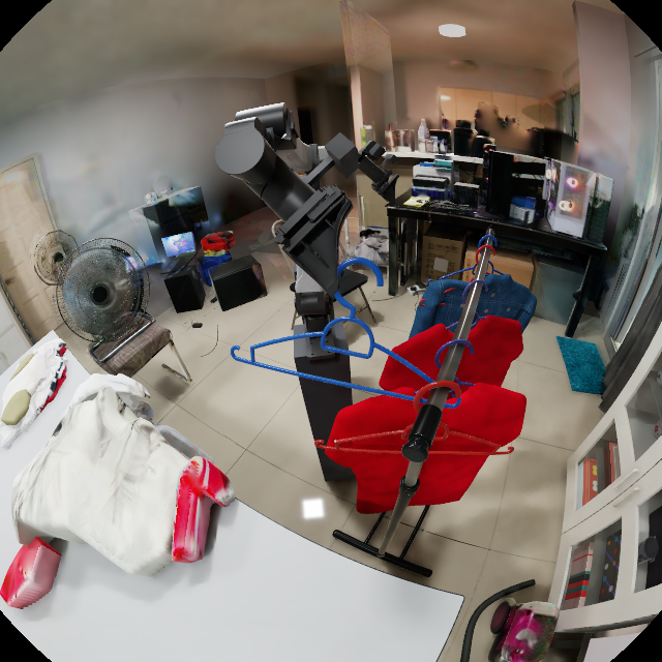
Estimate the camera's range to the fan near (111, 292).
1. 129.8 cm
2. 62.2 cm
1
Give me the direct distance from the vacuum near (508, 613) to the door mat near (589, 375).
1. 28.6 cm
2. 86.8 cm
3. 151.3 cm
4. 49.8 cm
3
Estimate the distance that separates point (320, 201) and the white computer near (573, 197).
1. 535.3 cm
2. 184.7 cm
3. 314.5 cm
2
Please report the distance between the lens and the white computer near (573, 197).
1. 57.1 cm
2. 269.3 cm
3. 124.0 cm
3
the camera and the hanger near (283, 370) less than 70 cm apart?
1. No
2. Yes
2
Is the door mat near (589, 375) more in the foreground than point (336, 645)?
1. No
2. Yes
1
